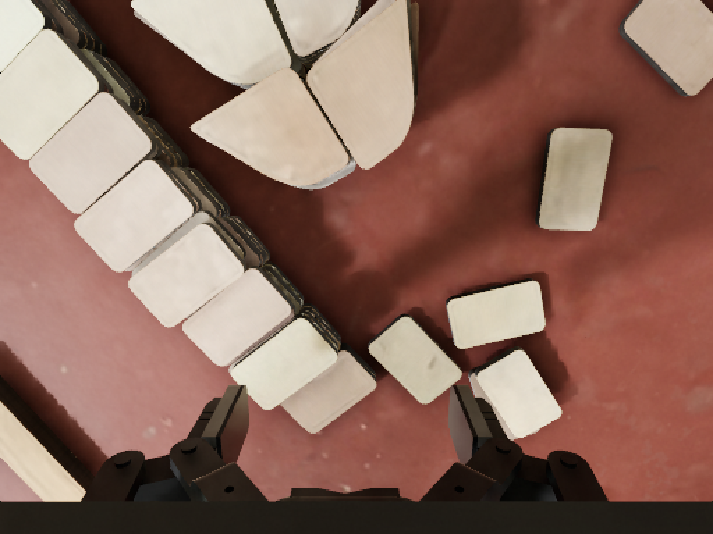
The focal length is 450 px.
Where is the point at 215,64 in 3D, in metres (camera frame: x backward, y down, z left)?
(-0.167, -0.075, 0.053)

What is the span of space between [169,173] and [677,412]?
0.294 m

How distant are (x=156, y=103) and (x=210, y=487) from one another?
17.0 centimetres

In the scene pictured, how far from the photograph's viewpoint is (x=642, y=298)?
0.769ft

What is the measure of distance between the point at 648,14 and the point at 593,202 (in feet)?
0.270

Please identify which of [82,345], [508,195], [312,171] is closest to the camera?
[312,171]

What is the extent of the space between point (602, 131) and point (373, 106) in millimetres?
115

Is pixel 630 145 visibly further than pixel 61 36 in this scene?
Yes

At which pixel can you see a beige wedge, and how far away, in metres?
(373, 118), 0.167 metres

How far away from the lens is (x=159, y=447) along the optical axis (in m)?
0.257

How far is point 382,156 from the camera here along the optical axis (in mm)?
171

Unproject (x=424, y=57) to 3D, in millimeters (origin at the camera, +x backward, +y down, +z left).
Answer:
(-204, -95, -31)

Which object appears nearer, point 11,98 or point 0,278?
point 11,98

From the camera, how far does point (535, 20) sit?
20.0cm

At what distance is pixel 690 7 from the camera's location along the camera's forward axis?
19.4cm

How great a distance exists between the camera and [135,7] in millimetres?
162

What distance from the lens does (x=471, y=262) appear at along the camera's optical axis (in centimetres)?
22.9

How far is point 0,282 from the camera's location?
23.1cm
